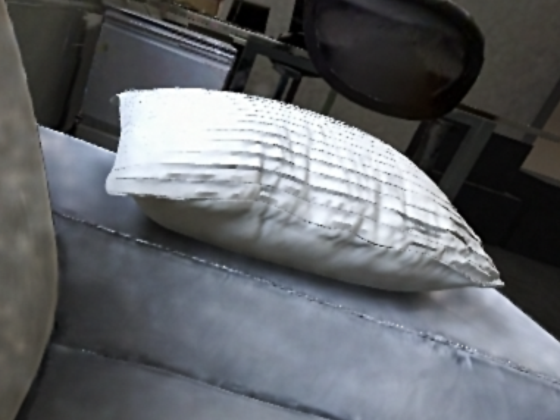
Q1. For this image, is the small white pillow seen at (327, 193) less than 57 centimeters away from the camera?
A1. Yes.

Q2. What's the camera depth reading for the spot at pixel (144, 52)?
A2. 119 centimeters.

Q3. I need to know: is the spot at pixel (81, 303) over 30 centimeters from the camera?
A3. Yes.

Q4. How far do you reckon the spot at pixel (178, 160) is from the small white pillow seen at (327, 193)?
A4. 15 centimeters.

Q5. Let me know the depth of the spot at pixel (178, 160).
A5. 39 centimeters.

